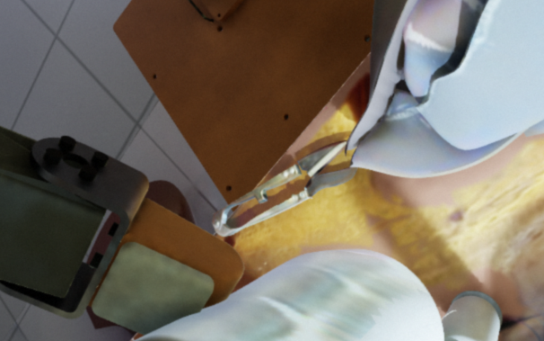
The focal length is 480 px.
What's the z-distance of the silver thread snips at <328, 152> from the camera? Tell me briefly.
Looking through the camera, the silver thread snips at <328, 152> is about 28.0 centimetres away.

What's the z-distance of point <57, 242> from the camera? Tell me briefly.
Looking through the camera, point <57, 242> is about 11.1 centimetres away.

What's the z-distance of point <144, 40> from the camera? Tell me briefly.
Looking through the camera, point <144, 40> is about 98.9 centimetres away.

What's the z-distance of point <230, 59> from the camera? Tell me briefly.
Looking through the camera, point <230, 59> is about 89.0 centimetres away.

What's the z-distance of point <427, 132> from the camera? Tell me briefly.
Looking through the camera, point <427, 132> is about 23.9 centimetres away.

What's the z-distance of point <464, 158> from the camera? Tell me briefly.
Looking through the camera, point <464, 158> is about 22.7 centimetres away.

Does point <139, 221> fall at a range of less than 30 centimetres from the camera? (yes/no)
yes

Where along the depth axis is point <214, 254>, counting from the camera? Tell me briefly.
Looking through the camera, point <214, 254> is about 12.2 centimetres away.

